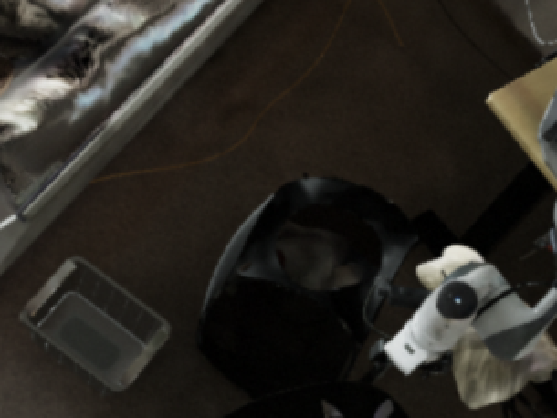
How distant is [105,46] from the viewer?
255.8 centimetres

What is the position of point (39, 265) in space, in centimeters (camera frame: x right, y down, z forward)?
(-61.8, 14.6, 318.7)

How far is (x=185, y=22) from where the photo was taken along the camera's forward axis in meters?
2.672

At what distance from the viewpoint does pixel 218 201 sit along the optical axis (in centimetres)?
340.0

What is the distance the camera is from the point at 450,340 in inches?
85.55

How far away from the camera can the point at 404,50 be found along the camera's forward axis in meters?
3.788

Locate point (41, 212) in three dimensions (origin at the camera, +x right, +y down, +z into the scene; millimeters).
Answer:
(-461, 7, 2392)

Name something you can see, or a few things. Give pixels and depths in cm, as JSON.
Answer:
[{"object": "clear plastic bin", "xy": [84, 331], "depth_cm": 313.8}]

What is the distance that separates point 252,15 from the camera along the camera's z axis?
370.5 centimetres

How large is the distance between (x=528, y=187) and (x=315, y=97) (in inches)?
34.40

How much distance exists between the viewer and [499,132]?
12.269 ft

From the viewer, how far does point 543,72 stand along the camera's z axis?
2.914 meters
